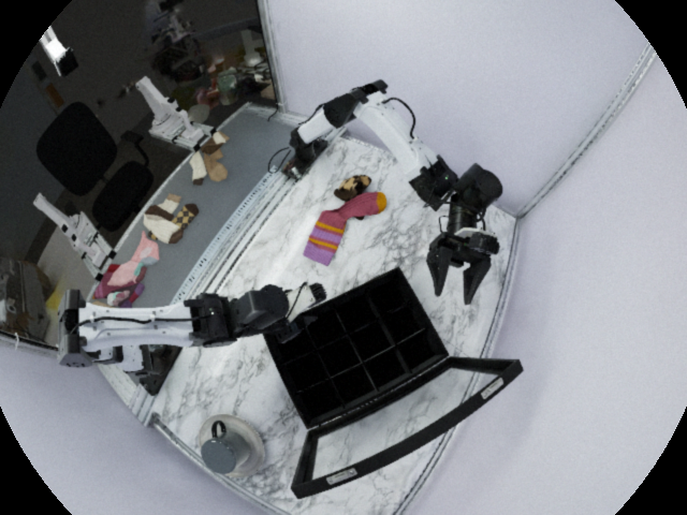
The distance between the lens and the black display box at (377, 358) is 0.59 m.
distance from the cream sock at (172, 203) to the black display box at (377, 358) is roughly 0.85 m
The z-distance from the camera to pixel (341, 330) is 0.61 m.
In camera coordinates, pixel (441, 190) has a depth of 0.45 m.
